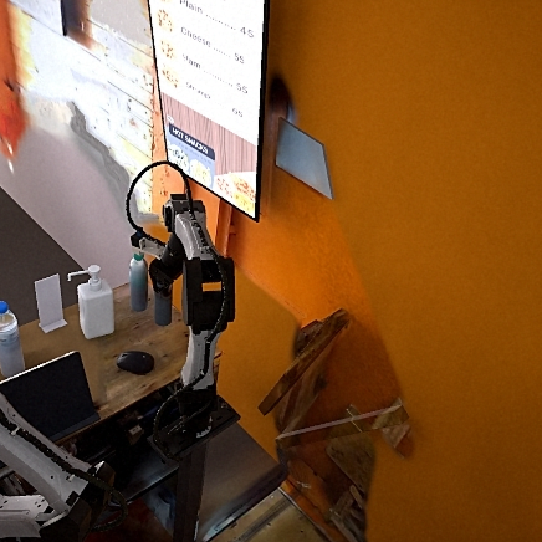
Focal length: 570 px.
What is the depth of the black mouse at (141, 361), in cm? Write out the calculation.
Actual size ≈ 9.7 cm
Edges: (117, 359), (155, 363)
Size in the image = √((155 − 117)² + (363 − 359)²) = 38 px
Depth = focal length × actual size / size in the image = 570 × 9.7 / 38 = 145.5 cm
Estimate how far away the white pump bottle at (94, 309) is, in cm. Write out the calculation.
Actual size ≈ 8.2 cm
Edges: (79, 310), (112, 308)
Size in the image = √((112 − 79)² + (310 − 308)²) = 33 px
Depth = focal length × actual size / size in the image = 570 × 8.2 / 33 = 141.6 cm
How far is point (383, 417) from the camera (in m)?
1.95
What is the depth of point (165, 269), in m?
1.31
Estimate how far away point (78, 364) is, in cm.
123.9
